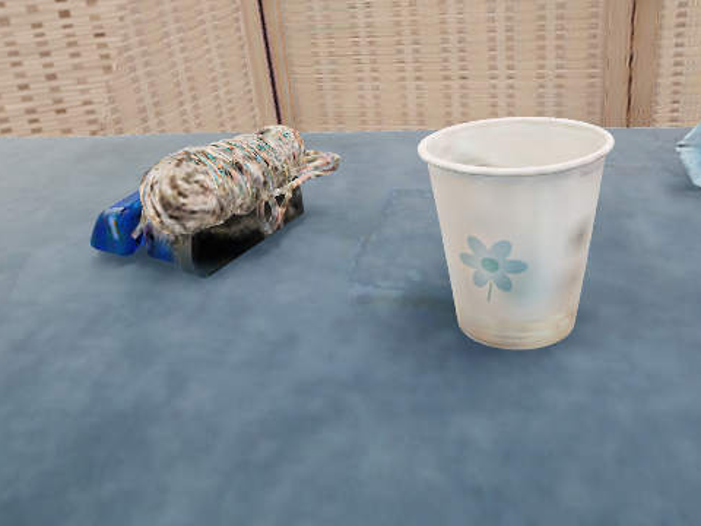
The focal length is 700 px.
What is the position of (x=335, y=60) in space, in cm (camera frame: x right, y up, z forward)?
(-2.1, 28.6, 98.6)

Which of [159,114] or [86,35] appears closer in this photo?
[86,35]

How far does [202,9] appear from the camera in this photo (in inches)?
37.82

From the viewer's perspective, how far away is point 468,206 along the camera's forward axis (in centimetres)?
25.8

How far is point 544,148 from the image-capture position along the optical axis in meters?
0.300

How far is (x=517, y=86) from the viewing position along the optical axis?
3.038 feet

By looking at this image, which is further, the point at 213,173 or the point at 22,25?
the point at 22,25

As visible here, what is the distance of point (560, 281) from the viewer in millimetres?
270

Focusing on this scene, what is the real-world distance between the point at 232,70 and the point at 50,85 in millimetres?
238

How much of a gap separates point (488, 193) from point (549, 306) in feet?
0.191

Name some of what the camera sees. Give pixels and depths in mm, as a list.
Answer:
- paper cup (544, 206): 248 mm

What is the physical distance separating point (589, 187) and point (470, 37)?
719 millimetres

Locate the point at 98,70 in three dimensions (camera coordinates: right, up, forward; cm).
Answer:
(-33.3, 25.5, 94.4)

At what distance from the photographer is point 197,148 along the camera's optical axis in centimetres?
36.5

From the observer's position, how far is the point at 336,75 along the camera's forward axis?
0.995 metres

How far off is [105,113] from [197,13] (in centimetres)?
18.4

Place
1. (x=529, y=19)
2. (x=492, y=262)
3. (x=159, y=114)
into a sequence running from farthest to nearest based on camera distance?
(x=159, y=114) > (x=529, y=19) > (x=492, y=262)

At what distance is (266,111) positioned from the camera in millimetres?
1040
